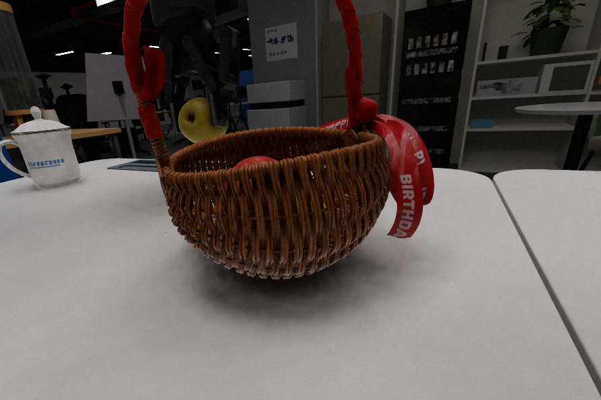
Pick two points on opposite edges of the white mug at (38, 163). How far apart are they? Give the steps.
Actual span ≈ 9.8 cm
Edge pixels: (36, 133), (41, 188)
Apparent span = √((41 - 36)² + (188 - 133)²) = 55 px
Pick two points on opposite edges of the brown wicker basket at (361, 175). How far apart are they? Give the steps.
Actual span ≈ 16.7 cm
Edge pixels: (151, 142), (362, 63)
Apparent span = √((362 - 151)² + (142 - 63)²) = 225 px
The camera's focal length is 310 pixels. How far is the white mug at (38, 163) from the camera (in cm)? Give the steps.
Depth = focal length × actual span / apparent span = 310 × 9.8 / 55 = 55.2 cm
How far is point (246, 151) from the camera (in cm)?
32.4
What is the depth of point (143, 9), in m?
0.19
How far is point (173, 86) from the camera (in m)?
0.39
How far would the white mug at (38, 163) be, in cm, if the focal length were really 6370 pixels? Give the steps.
Depth = focal length × actual span / apparent span = 6370 × 9.8 / 55 = 1135.0 cm
